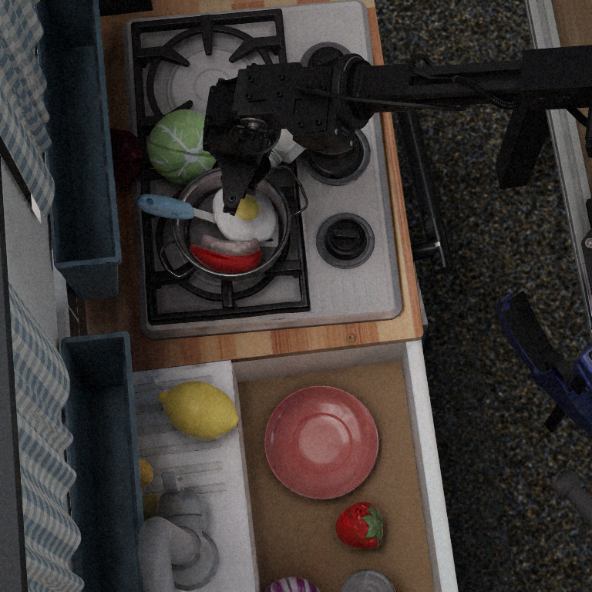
### How far does the camera sit from the red plate at x=323, y=438? (Unit: centimetres)
124.7 centimetres

### How far does the camera sit from the tap spout at x=156, y=544? (Unit: centimetres)
93.0 centimetres

### How far does the camera sit from the lemon at x=196, y=400? (Unit: centimetres)
113.2 centimetres

### How far does the camera sit from the light blue utensil handle at x=163, y=210? (Unit: centimetres)
114.0 centimetres

### How far does the camera sit from the oven door at x=428, y=199? (Unit: centimetres)
128.2 centimetres

### How far does the camera sit from point x=261, y=533? (Unit: centimetres)
123.7 centimetres

### Point x=219, y=348 — depth? (Unit: centimetres)
119.1 centimetres

### Quick check: how far is the lemon at x=196, y=400 from point x=355, y=513? (Unit: centimetres)
17.4 centimetres

